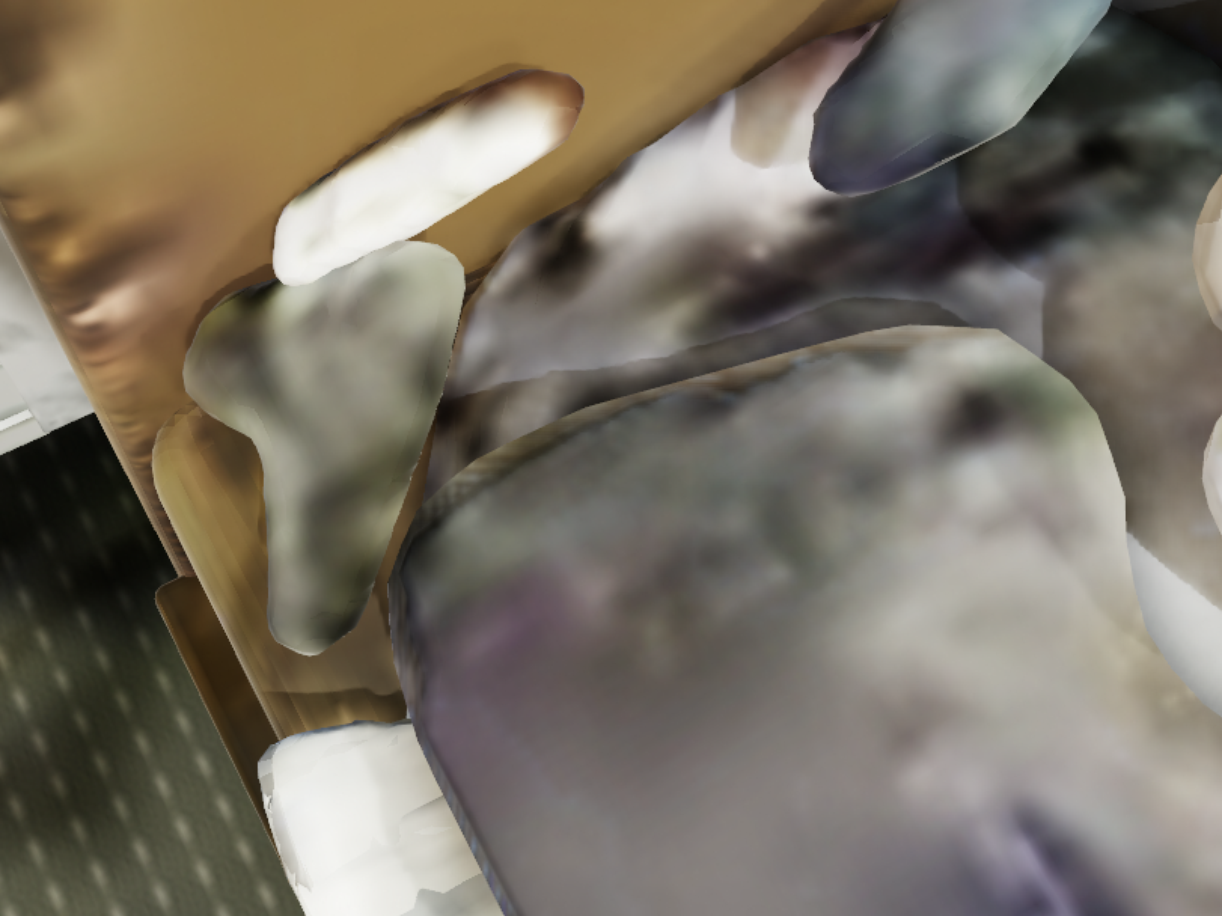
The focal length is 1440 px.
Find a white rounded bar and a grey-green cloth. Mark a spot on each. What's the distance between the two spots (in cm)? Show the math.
White rounded bar: at (342, 216), depth ≈ 33.2 cm
Grey-green cloth: at (312, 409), depth ≈ 33.7 cm
Offset across the image ≈ 4.5 cm
Depth offset = 33.7 - 33.2 = 0.5 cm
Total distance = √(offset across the image² + depth offset²) = √(4.5² + 0.5²) = 4.5 cm
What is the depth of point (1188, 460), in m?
0.355
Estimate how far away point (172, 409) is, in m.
0.427
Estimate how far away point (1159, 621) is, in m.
0.339
